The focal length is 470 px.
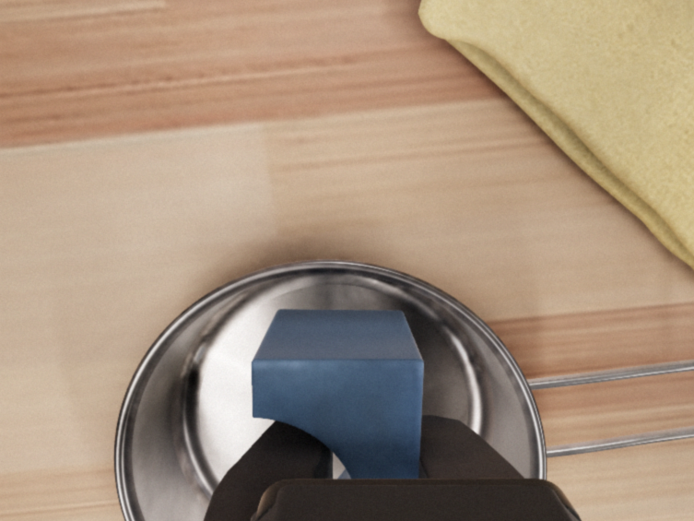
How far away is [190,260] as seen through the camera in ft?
0.43

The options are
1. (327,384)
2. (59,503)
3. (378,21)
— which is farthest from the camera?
(59,503)

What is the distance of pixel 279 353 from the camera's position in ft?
0.28

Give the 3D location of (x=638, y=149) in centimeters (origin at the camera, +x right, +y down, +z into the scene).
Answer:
(7.2, -2.7, 11.8)

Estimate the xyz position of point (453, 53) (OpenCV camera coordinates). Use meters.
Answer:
(0.027, -0.053, 0.122)

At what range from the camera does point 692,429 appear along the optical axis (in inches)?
4.38

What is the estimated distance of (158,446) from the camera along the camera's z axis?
0.12 meters

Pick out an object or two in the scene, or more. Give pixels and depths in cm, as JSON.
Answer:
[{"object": "blue arch block", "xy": [332, 386], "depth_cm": 8.3}]

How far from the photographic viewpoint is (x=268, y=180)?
0.13 metres

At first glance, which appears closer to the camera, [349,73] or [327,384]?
[327,384]

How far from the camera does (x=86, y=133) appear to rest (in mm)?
124

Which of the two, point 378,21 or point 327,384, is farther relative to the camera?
point 378,21

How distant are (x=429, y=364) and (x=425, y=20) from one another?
0.09 metres

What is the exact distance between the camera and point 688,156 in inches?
4.67

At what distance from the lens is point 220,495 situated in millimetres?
71

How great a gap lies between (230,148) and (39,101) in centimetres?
5.0

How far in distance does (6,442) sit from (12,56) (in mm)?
107

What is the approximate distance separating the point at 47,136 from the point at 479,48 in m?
0.11
